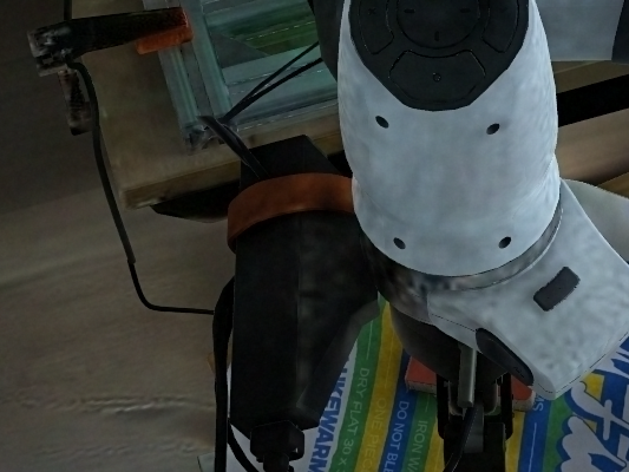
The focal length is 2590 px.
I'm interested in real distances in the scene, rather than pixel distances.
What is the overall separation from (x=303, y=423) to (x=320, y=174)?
11.5 centimetres

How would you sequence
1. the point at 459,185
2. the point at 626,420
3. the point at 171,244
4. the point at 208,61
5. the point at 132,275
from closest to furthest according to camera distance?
the point at 459,185 < the point at 626,420 < the point at 208,61 < the point at 132,275 < the point at 171,244

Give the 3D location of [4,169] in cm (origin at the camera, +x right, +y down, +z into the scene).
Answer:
(-32.0, -6.9, 267.1)

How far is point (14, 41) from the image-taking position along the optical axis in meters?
2.75

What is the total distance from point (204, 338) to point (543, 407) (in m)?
1.15

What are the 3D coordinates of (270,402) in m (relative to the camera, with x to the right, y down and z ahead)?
(-0.019, 0.071, 1.102)

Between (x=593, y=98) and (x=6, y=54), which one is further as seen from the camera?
(x=6, y=54)

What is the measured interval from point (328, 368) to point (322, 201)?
3.07 inches

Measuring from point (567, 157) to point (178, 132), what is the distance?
0.90 m

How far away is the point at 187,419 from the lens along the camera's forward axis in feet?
8.25

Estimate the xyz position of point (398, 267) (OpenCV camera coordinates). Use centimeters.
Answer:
(3.5, 1.3, 108.1)

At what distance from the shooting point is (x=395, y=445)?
4.705ft

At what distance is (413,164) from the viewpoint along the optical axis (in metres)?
1.00

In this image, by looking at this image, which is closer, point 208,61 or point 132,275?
point 208,61

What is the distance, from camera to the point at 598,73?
181.9cm

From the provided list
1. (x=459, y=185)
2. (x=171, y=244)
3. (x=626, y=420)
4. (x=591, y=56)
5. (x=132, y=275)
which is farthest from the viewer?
(x=171, y=244)

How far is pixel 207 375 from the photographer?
2536 millimetres

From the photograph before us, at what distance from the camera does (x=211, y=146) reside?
1.79 metres

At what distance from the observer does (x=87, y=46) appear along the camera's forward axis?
1776 mm

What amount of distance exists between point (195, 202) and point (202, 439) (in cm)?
70.7

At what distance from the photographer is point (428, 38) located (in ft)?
3.21

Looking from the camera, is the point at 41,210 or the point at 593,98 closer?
the point at 593,98

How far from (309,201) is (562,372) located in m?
0.14
